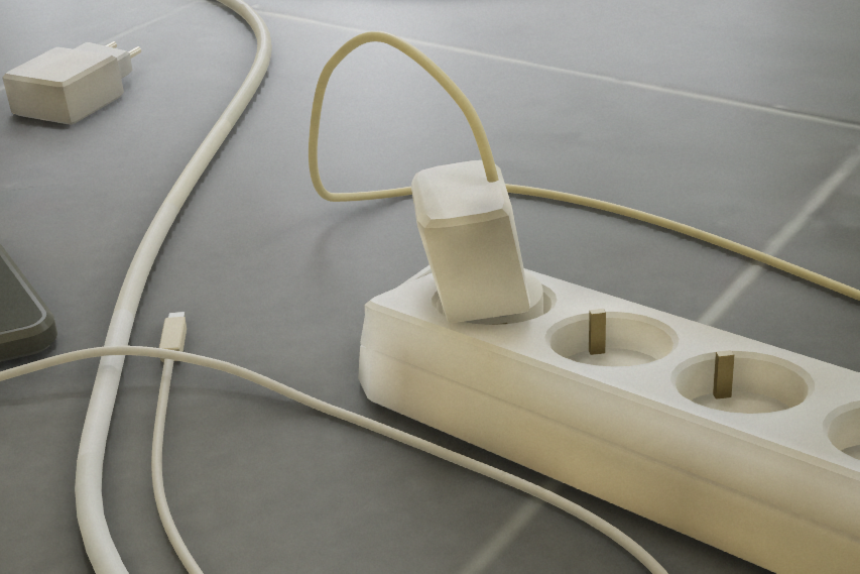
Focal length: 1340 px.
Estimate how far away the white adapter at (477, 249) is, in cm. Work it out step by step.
Physical span ≈ 5.6 cm
Edge pixels: (452, 163), (499, 323)
Apparent span = sqrt((499 - 452)^2 + (323 - 163)^2) = 167 px
Distance = focal length * physical span / apparent span = 1340 * 5.6 / 167 = 44.9 cm
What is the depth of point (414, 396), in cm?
45.9
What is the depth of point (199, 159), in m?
0.64
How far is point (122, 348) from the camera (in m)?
0.49
